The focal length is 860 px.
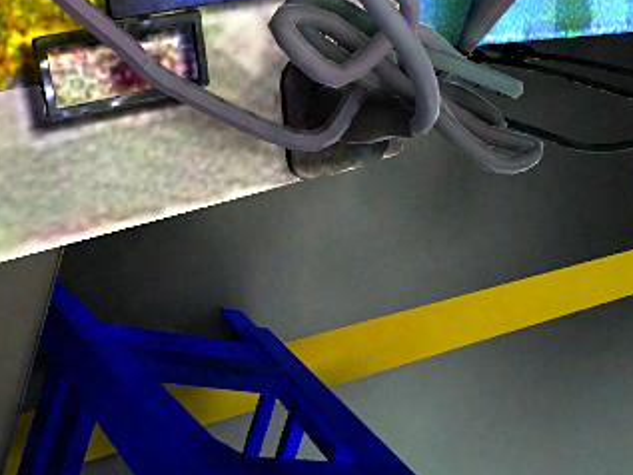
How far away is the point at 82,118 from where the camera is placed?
0.24m

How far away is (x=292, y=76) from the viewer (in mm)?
275

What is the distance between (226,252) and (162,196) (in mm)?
1103

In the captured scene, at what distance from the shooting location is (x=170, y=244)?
1299mm

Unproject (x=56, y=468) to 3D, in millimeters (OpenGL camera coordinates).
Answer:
(-311, -275, -1020)

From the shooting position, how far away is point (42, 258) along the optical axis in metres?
0.86

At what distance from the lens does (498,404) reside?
183.9cm

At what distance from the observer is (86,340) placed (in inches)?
40.14

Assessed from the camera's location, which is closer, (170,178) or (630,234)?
(170,178)

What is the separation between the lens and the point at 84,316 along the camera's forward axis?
3.584ft

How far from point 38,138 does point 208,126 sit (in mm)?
54

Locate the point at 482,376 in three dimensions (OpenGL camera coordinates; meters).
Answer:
(0.329, -0.277, -1.788)

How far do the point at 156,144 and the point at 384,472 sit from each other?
31.43 inches

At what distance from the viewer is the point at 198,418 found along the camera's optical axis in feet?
4.63

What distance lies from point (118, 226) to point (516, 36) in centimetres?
25.9

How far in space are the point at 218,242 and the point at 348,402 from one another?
0.44 m

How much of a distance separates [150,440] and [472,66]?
0.71m

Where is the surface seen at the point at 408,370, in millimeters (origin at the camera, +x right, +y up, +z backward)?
(170, -249, -1663)

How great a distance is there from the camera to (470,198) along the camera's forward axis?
1641 mm
